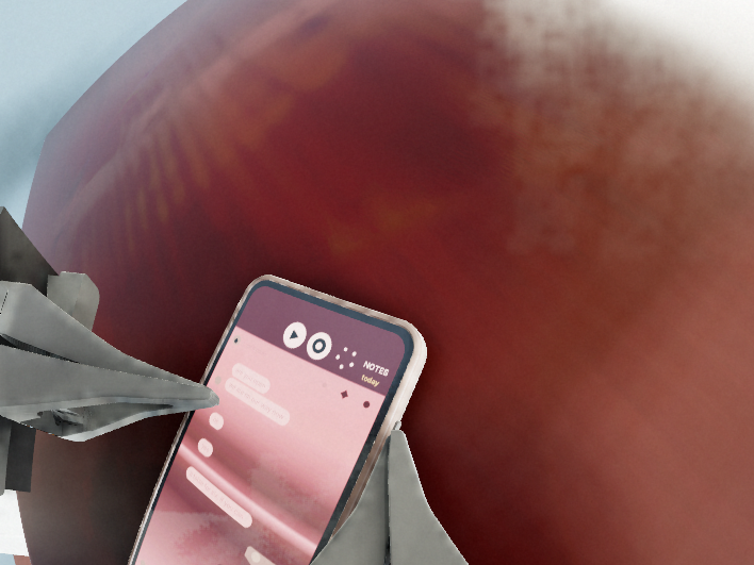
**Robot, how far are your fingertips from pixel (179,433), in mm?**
~86 mm

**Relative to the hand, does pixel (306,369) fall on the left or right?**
left

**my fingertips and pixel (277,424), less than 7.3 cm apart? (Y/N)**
Y

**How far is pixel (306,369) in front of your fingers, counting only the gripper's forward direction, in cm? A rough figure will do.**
~2 cm

